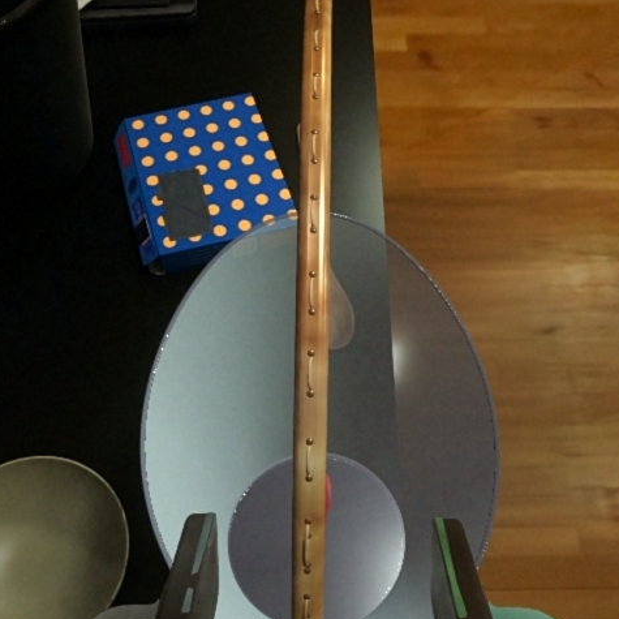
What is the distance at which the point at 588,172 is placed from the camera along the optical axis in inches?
71.88

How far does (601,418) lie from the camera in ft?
5.03

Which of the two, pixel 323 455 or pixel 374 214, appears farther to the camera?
pixel 374 214

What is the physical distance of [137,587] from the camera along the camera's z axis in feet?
2.19

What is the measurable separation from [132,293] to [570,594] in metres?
1.03

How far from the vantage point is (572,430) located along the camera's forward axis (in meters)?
1.52

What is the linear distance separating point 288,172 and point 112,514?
1.403ft

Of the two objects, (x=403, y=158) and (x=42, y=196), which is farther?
(x=403, y=158)

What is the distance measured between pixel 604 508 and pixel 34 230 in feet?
3.81

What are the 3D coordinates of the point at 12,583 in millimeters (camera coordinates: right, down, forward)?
(-257, 237, 663)

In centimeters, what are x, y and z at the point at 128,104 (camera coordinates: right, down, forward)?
(-22.0, -24.9, 92.9)

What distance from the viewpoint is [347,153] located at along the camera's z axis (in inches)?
35.22

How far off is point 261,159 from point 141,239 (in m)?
0.16

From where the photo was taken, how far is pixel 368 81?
948 millimetres

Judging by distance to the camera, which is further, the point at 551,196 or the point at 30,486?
the point at 551,196

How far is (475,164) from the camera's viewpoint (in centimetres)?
183.6

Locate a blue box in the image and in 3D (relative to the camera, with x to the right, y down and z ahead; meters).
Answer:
(200, 197), at (-0.117, -0.120, 0.815)

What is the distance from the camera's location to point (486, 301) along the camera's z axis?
65.35 inches
